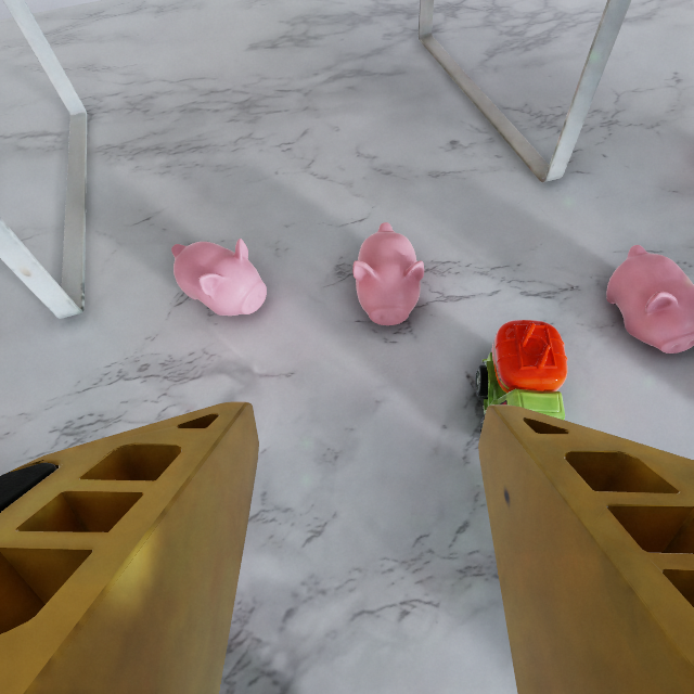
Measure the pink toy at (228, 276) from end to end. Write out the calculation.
Physical size ≈ 4.1 cm
Endpoints: (176, 282), (258, 274)
Size in the image = √((258 − 176)² + (282 − 274)²) = 82 px
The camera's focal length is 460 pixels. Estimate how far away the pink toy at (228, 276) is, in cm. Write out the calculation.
Depth = focal length × physical size / size in the image = 460 × 4.1 / 82 = 23.0 cm
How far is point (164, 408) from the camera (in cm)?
20.7
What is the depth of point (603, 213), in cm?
26.0
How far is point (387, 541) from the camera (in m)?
0.171
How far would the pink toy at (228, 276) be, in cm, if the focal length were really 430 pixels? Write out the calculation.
Depth = focal length × physical size / size in the image = 430 × 4.1 / 82 = 21.5 cm
